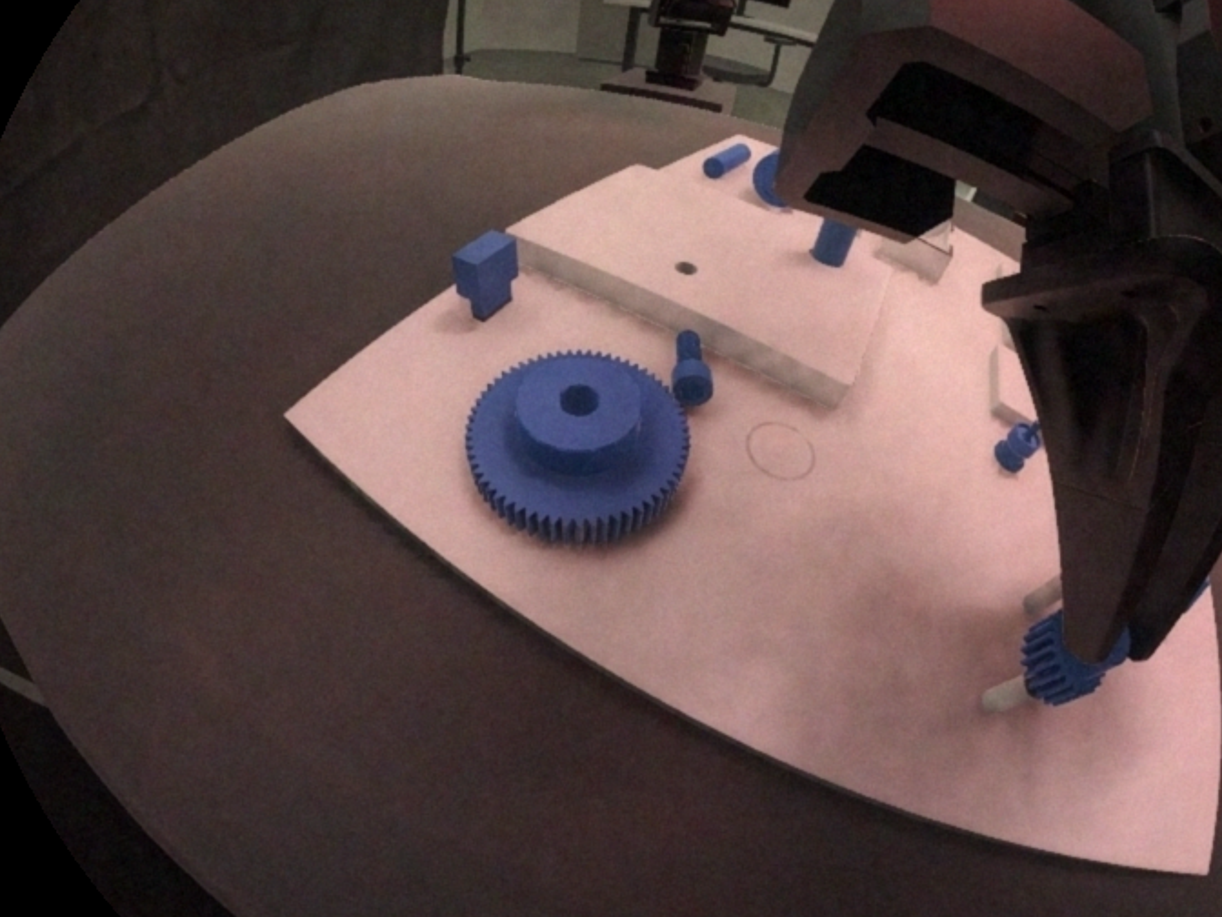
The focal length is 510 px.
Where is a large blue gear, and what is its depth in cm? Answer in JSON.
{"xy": [564, 463], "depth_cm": 12.2}
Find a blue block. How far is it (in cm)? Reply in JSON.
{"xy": [479, 279], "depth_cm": 15.5}
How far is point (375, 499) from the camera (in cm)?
12.2
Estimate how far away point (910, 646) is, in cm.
11.9
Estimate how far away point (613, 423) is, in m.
0.126
